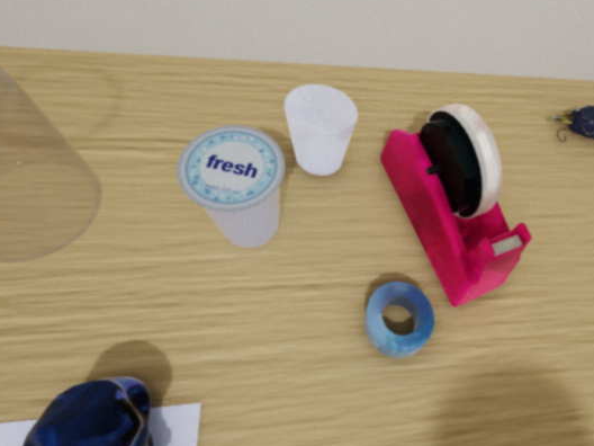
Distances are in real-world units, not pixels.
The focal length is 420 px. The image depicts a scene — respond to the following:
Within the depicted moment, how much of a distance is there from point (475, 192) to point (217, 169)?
0.193 m

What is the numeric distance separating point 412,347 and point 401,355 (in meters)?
0.015

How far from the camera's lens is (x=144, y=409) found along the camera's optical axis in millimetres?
323

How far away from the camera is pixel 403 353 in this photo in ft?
1.064

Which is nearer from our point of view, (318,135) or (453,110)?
(453,110)

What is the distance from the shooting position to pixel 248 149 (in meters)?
0.320

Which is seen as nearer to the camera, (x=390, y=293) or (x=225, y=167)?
(x=225, y=167)

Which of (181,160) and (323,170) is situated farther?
(323,170)

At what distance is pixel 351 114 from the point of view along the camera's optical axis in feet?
1.144

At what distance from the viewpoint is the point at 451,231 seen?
324mm

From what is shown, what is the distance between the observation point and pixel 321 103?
355 mm

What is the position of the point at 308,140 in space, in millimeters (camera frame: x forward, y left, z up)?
(360, -16, 72)

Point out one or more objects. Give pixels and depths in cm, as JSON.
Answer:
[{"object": "white cup", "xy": [322, 151], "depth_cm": 37.1}, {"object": "dark blue artificial flower", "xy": [110, 421], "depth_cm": 28.4}, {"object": "sealed plastic cup", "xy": [241, 154], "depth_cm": 31.8}]

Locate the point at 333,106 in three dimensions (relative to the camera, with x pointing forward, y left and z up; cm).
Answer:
(35.3, -3.6, 10.0)

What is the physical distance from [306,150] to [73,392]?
230mm

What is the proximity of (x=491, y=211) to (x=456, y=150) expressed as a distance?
72 mm

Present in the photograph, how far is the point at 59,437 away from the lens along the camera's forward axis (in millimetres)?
274

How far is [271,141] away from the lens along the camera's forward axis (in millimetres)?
322
